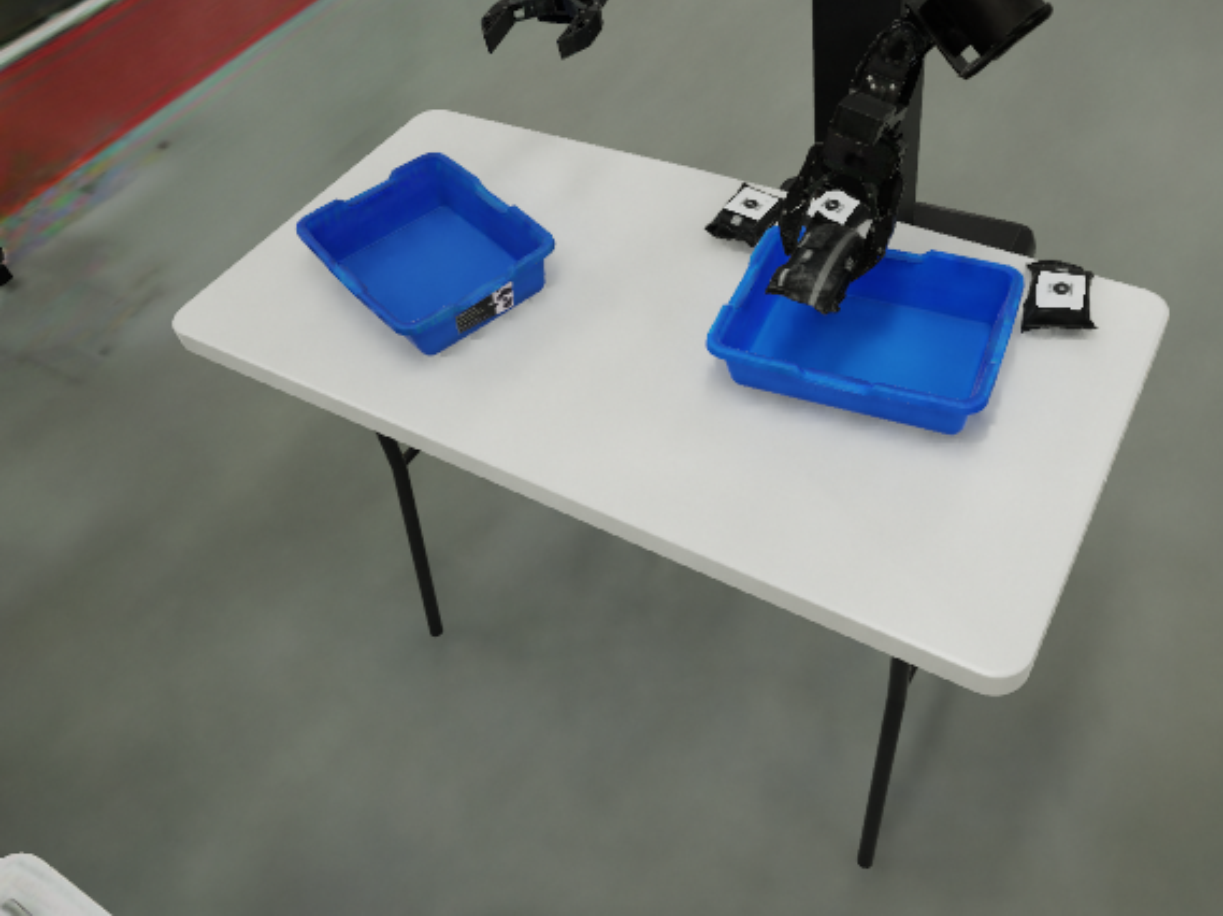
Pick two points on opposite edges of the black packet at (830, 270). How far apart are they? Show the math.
Physical size ~ 7.2 cm
Endpoints: (793, 252), (851, 281)
Apparent size = sqrt((851 - 793)**2 + (281 - 252)**2) = 65 px
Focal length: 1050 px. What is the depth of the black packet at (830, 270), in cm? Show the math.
Depth = focal length * physical size / apparent size = 1050 * 7.2 / 65 = 116.3 cm
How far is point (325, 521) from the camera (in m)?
2.161
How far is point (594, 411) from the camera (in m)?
1.245
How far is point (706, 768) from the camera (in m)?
1.724
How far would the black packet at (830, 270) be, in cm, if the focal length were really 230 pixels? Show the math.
Depth = focal length * physical size / apparent size = 230 * 7.2 / 65 = 25.5 cm
